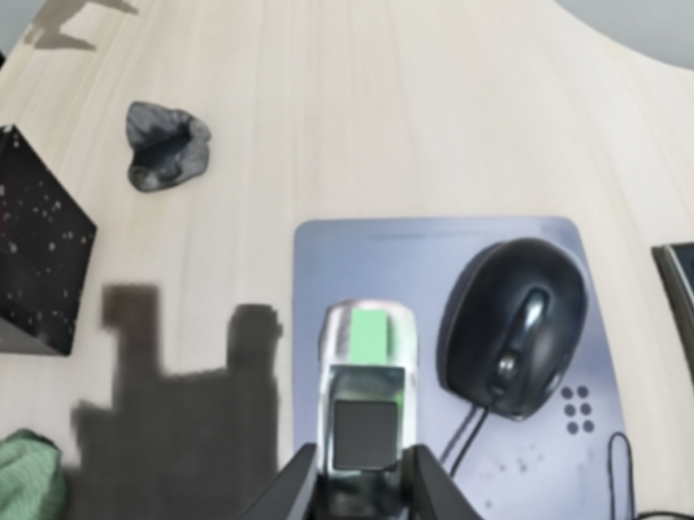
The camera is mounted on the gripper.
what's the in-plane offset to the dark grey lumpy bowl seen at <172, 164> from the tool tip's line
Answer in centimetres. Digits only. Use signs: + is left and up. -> [+13.7, +3.4]
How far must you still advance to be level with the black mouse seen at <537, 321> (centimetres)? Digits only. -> 11.3
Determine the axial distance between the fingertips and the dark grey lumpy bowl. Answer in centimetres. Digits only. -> 22.2
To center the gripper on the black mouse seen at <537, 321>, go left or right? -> right
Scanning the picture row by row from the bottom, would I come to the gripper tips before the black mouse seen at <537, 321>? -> yes
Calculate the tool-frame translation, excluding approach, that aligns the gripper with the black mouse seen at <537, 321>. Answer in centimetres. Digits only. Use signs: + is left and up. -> [-8.0, -2.4]
